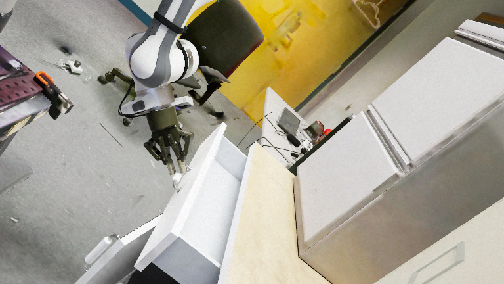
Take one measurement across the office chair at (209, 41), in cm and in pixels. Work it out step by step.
Actual span ≈ 43.2 cm
Endpoints: (192, 20), (233, 71)
Span in the image = √((233 - 192)² + (71 - 20)²) = 65 px
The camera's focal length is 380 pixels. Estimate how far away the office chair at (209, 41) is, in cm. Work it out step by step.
Distance = focal length · actual span / span in the image = 380 · 43.2 / 65 = 252.6 cm
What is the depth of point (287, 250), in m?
0.901
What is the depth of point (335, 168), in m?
1.026
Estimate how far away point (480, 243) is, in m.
0.319
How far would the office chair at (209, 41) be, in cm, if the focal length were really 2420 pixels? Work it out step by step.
Distance = focal length · actual span / span in the image = 2420 · 43.2 / 65 = 1608.4 cm
